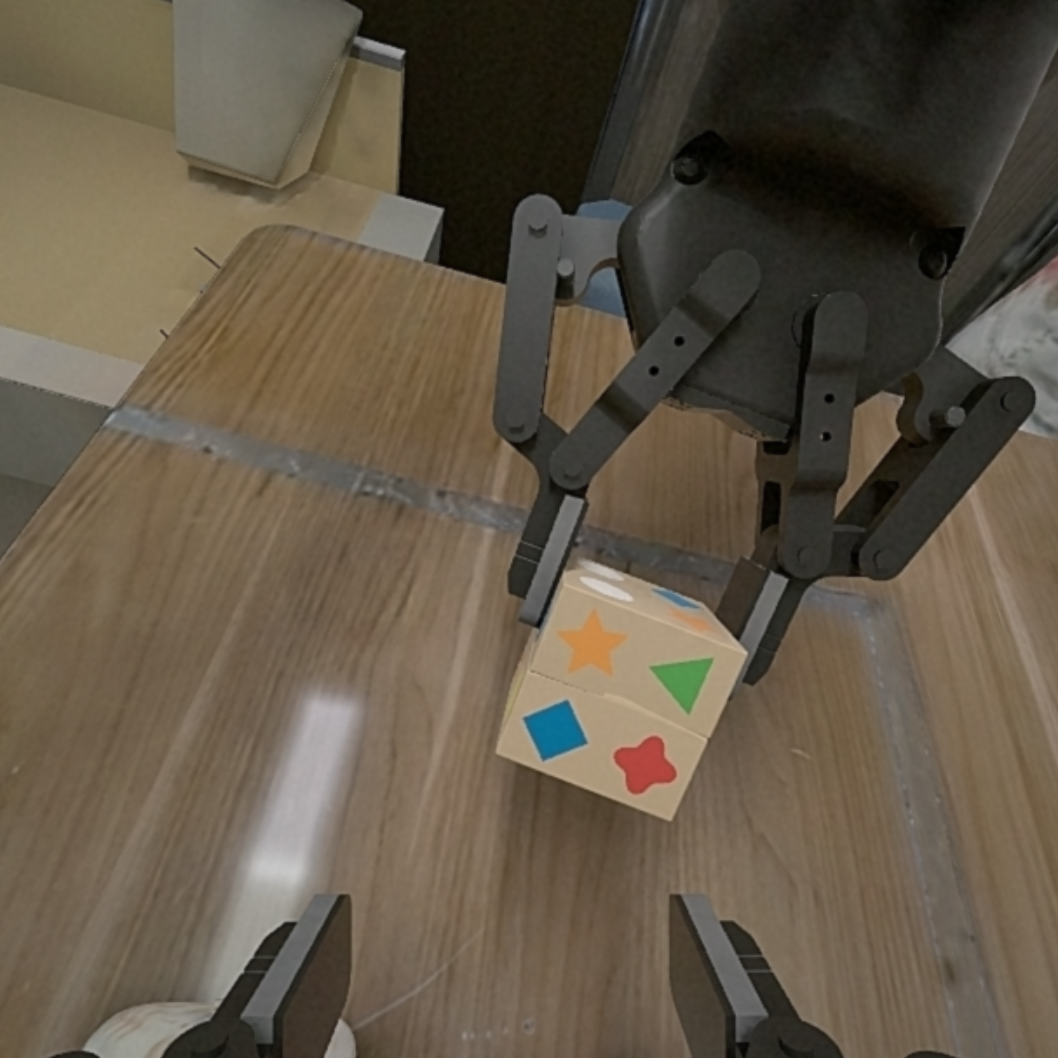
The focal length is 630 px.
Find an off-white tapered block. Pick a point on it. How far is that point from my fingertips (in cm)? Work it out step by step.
Where the fingertips would meet: pixel (510, 936), depth ~ 13.4 cm
Off-white tapered block: pixel (255, 122), depth ~ 129.1 cm
Ahead = object depth - fingertip depth = 129.1 - 13.4 = 115.7 cm
Right of the fingertips ~ -54.6 cm
Down from the fingertips ~ -92.2 cm
Distance = sqrt(ahead**2 + right**2 + down**2) = sqrt(115.7**2 + (-54.6)**2 + (-92.2)**2) = 157.7 cm
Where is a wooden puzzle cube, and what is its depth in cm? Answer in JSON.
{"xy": [642, 670], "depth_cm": 15.6}
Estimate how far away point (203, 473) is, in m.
0.340
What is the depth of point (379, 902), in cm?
24.9
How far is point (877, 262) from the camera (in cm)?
15.2
